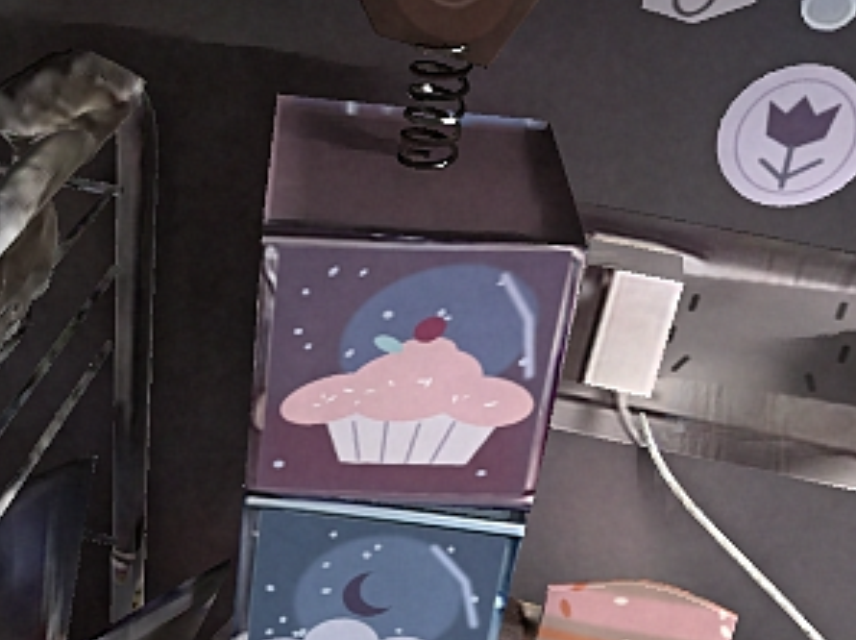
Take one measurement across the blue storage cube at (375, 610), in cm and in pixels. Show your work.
True span: about 8.5 cm
Opposite edges: (234, 598), (501, 621)
Span in the image = sqrt((501 - 234)^2 + (621 - 598)^2) = 268 px
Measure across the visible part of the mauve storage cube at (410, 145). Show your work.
True span: about 8.9 cm
Opposite edges: (274, 134), (561, 159)
Span in the image = sqrt((561 - 274)^2 + (159 - 134)^2) = 288 px
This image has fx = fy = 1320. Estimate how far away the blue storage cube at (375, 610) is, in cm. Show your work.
Distance = focal length * true span / span in the image = 1320 * 8.5 / 268 = 41.9 cm
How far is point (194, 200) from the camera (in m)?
0.522
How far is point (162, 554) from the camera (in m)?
0.628
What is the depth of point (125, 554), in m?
0.600
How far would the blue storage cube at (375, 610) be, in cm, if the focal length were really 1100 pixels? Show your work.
Distance = focal length * true span / span in the image = 1100 * 8.5 / 268 = 34.9 cm
